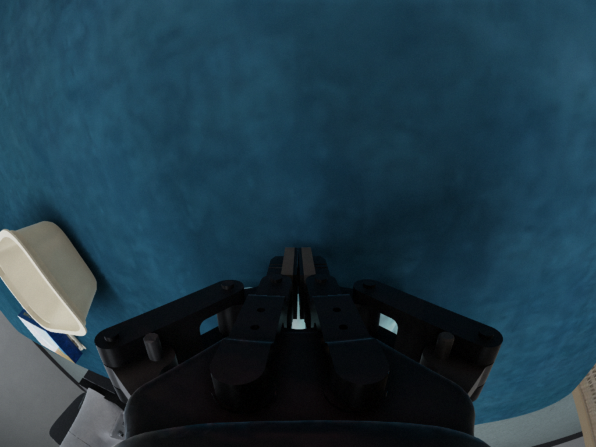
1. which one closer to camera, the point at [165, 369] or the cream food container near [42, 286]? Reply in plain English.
Of the cream food container near [42, 286] and the point at [165, 369], the one nearer the lens is the point at [165, 369].
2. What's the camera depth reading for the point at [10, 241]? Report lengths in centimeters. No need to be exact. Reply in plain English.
The point at [10, 241] is at a depth of 21 centimetres.
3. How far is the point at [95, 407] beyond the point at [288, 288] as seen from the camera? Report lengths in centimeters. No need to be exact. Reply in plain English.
The depth of the point at [95, 407] minus the depth of the point at [288, 288] comes out to 41 centimetres.
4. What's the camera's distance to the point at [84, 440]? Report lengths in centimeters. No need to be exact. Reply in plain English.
The distance from the camera to the point at [84, 440] is 44 centimetres.
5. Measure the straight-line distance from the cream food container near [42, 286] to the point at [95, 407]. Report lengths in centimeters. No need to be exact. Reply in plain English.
The segment joining the cream food container near [42, 286] and the point at [95, 407] has a length of 47 centimetres.
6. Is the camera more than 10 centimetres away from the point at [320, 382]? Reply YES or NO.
NO
